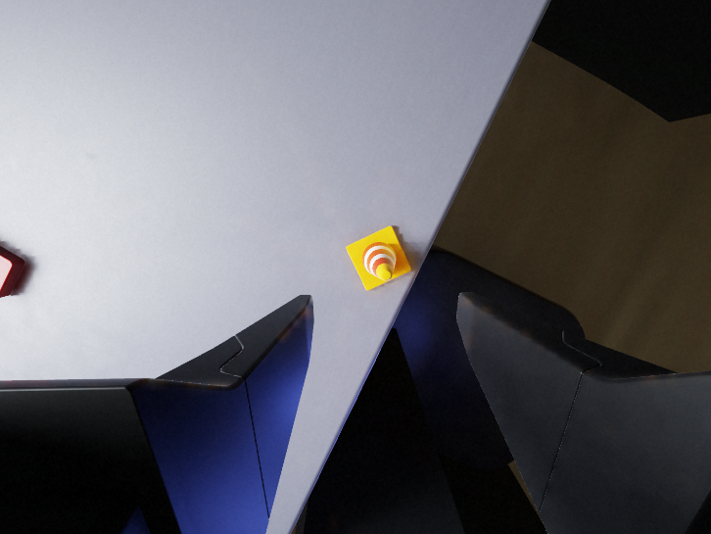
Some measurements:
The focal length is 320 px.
depth of the spot at <458, 375> relative to the toy traffic cone at pixel <390, 261>, how much more
[mm]

609 mm

What is the depth value of the spot at <251, 52>? [mm]

161 mm

does the spot at <550, 315> sit further than 400 mm away from the lens

yes

I'd like to know the distance between the toy traffic cone at pixel <390, 261> and the spot at <432, 339>. [mm]

639 mm

